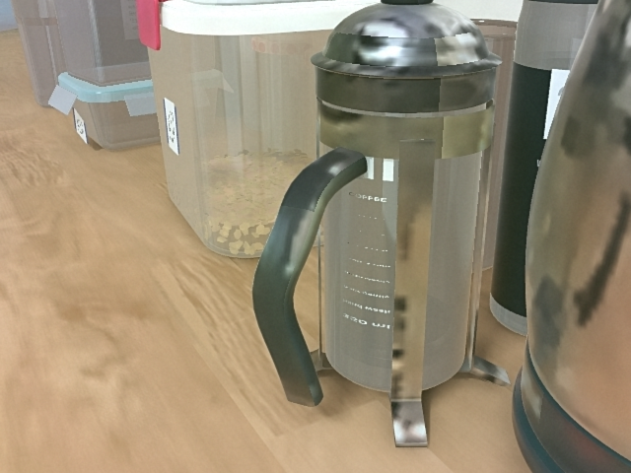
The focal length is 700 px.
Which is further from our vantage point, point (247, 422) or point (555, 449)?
point (247, 422)

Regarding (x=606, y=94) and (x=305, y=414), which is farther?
(x=305, y=414)

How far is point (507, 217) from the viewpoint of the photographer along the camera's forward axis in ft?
1.026

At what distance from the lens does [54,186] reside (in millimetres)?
529

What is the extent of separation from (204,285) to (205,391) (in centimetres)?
9.6

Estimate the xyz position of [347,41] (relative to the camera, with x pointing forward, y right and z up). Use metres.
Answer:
(0.229, 0.011, 0.064)

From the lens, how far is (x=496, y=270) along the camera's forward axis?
0.329m

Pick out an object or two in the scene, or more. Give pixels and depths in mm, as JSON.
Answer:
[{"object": "french press", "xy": [420, 59], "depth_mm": 220}]

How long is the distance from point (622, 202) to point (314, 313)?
192 millimetres

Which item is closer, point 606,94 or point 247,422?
point 606,94

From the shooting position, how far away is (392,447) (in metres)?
0.258

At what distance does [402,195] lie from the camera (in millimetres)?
234

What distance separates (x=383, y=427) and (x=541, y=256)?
0.312ft

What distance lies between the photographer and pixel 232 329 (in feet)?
1.102

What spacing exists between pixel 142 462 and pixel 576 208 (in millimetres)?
172

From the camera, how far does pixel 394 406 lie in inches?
10.49

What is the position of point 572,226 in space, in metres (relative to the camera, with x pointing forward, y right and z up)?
(0.199, 0.073, 0.003)

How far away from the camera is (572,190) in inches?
7.85
